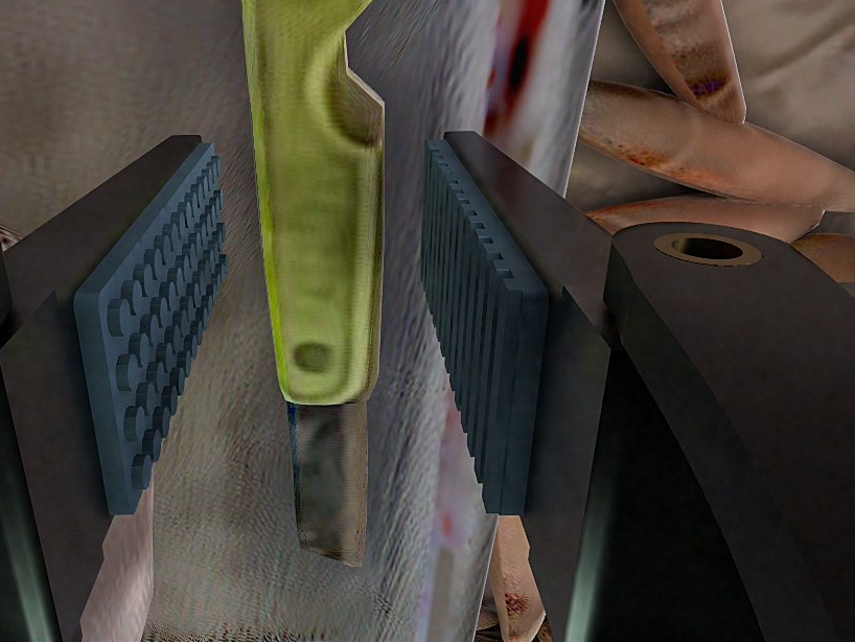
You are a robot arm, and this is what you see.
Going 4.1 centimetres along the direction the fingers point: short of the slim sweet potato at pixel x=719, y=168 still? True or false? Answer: true
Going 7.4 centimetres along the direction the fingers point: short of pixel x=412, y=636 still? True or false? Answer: false
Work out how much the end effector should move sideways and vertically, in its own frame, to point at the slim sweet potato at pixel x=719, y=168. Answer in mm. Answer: 113 millimetres right, then 17 millimetres down
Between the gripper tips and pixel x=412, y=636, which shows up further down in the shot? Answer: pixel x=412, y=636
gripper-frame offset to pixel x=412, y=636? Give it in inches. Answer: 1.0 inches right, then 5.5 inches down, then 1.8 inches forward
